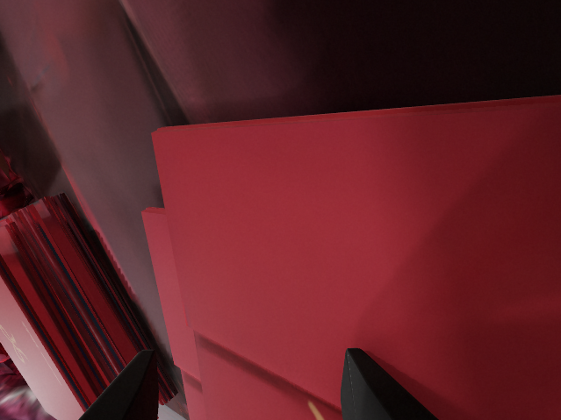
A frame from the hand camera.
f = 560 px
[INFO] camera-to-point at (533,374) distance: 0.09 m.
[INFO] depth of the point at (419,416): 0.09 m.
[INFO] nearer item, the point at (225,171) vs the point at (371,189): The point at (371,189).
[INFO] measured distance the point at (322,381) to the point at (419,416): 0.05 m.
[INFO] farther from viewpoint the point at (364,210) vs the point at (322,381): The point at (322,381).
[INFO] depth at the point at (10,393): 0.49 m.
